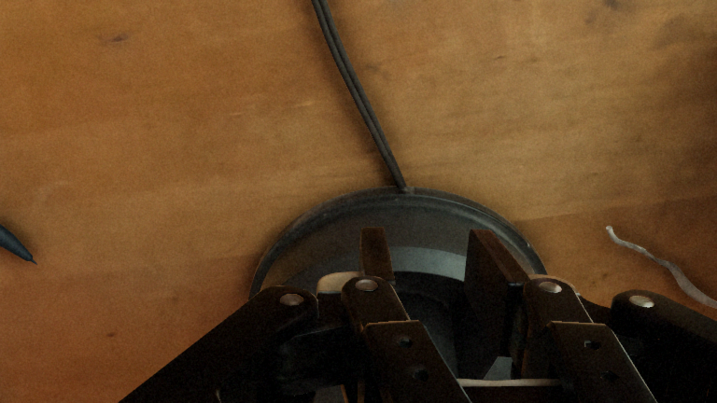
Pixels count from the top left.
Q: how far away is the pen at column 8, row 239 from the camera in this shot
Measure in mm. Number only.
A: 303
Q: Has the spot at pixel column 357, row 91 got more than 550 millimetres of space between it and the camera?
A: no
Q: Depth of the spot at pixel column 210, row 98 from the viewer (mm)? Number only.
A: 265
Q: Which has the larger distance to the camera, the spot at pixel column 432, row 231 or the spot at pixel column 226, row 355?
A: spot at pixel column 432, row 231
